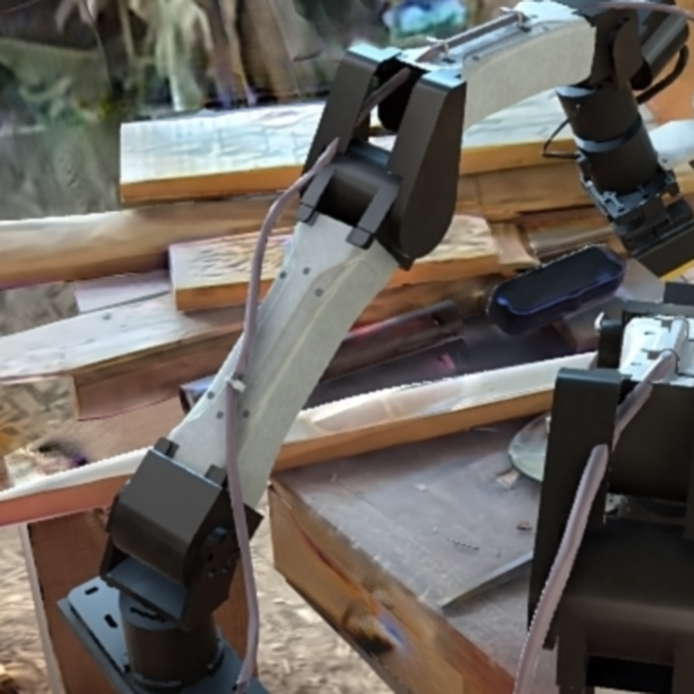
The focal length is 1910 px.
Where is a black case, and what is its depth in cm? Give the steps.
Pixel: (573, 286)
Edges: (490, 318), (625, 260)
Size in pixels = sqrt((625 - 490)^2 + (318 - 260)^2) = 147 px
Actual size ≈ 12.7 cm
Depth = focal length * actual size / size in pixels = 1910 * 12.7 / 147 = 165.0 cm
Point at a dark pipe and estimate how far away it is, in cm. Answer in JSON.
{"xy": [394, 344], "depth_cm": 157.4}
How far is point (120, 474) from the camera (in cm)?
145.0
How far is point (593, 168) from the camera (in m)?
1.55
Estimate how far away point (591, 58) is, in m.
1.44
